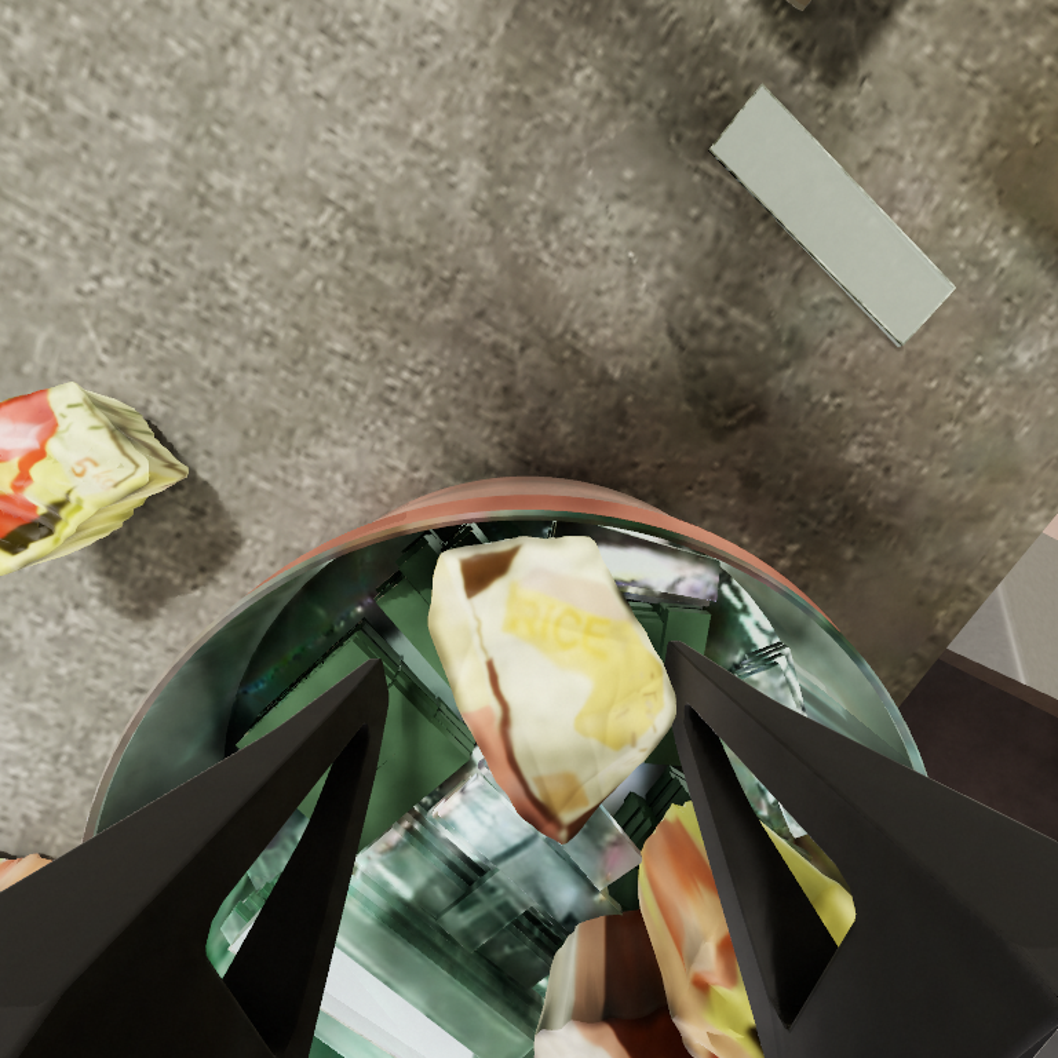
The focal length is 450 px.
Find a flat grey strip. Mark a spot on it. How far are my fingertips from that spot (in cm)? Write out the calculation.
Where the fingertips would meet: at (525, 670), depth ≈ 11.2 cm
Flat grey strip: at (772, 149), depth ≈ 14.9 cm
Forward = object depth − fingertip depth = 14.9 − 11.2 = 3.7 cm
Right of the fingertips ≈ 8.2 cm
Down from the fingertips ≈ -16.1 cm
Total distance = √(forward² + right² + down²) = √(3.7² + 8.2² + (-16.1)²) = 18.4 cm
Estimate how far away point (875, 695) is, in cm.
11.1
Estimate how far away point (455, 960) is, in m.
0.144
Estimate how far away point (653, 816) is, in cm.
14.9
